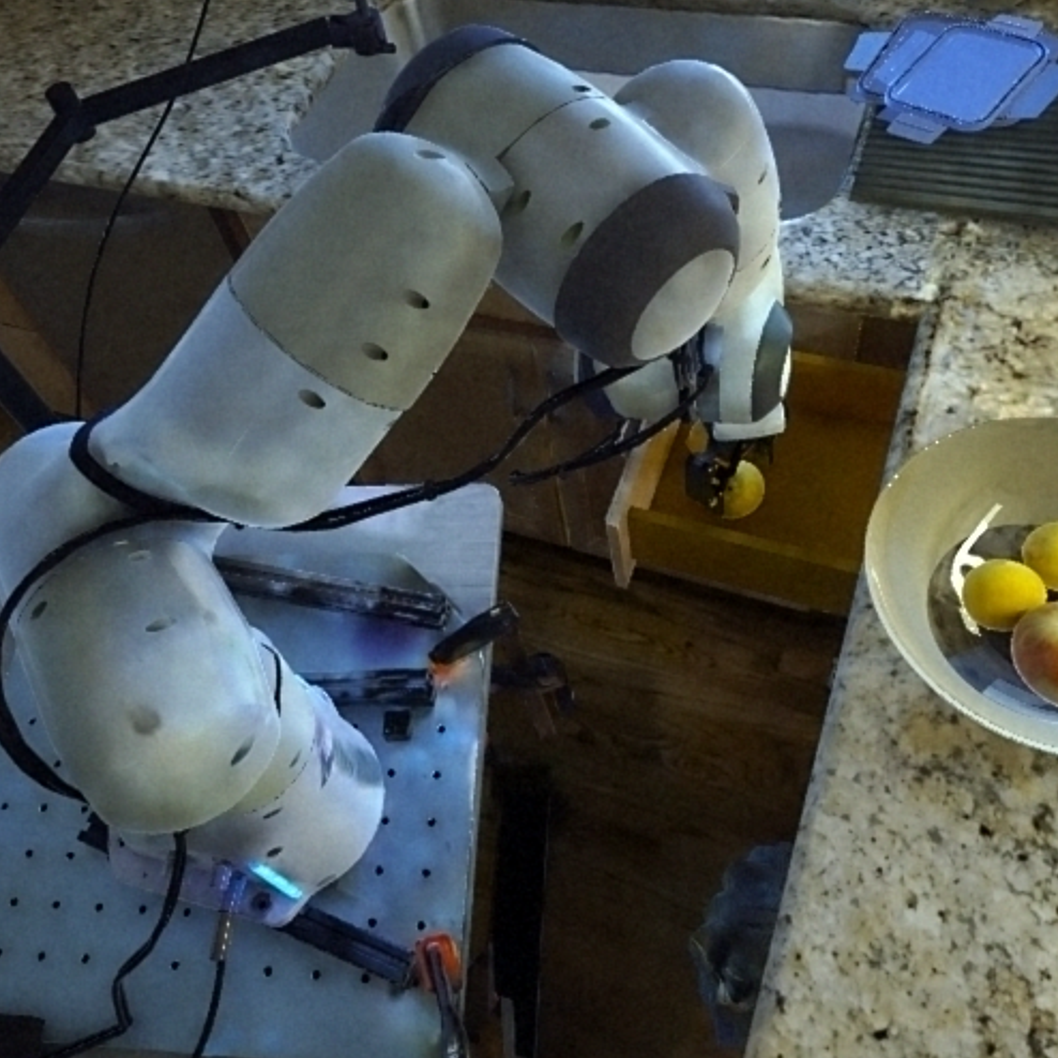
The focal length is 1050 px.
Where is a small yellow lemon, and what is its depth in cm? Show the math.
Location: (1007, 600)
Edges: (970, 618), (1029, 567)
Size in pixels = sqrt((1029 - 970)^2 + (618 - 567)^2) = 78 px
True size: about 6.1 cm
Distance = focal length * true size / size in pixels = 1050 * 6.1 / 78 = 82.1 cm
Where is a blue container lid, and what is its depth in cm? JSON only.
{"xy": [945, 65], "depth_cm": 124.3}
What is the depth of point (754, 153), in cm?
58.1
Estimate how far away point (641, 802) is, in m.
1.740
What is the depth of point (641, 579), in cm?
197.7
